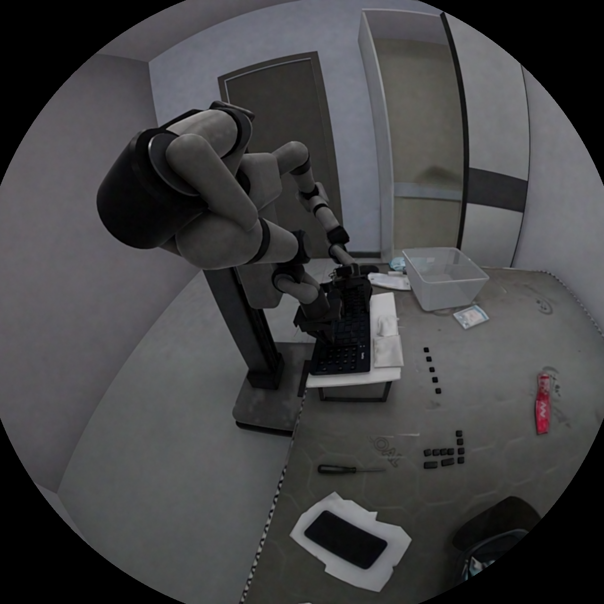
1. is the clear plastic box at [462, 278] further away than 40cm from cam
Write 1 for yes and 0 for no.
1
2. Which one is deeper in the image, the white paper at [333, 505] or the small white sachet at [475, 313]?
small white sachet
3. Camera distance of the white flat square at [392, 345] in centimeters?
49.9
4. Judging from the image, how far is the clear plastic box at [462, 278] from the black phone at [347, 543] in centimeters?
104.9
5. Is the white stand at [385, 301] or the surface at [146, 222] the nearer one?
surface at [146, 222]
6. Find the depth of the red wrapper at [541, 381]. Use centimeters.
38.7
